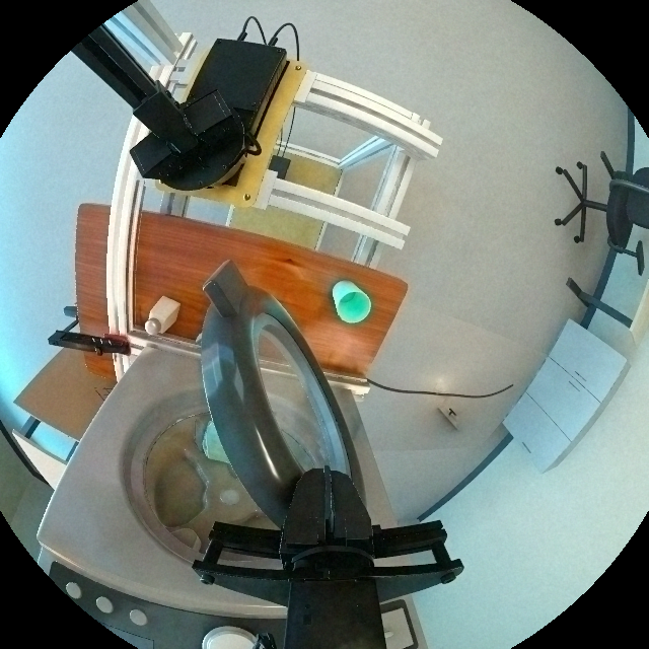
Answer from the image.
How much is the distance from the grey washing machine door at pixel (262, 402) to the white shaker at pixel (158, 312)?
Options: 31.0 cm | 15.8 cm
31.0 cm

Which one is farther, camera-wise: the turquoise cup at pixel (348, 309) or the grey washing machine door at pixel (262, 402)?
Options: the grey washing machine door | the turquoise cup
the turquoise cup

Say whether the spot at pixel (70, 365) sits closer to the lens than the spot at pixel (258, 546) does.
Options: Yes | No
No

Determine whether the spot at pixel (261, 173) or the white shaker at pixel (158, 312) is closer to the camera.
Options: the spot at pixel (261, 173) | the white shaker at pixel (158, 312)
the spot at pixel (261, 173)

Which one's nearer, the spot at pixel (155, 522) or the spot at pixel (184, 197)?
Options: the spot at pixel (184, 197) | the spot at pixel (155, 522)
the spot at pixel (155, 522)

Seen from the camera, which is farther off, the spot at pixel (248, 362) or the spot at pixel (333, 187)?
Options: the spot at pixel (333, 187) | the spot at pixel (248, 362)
the spot at pixel (333, 187)

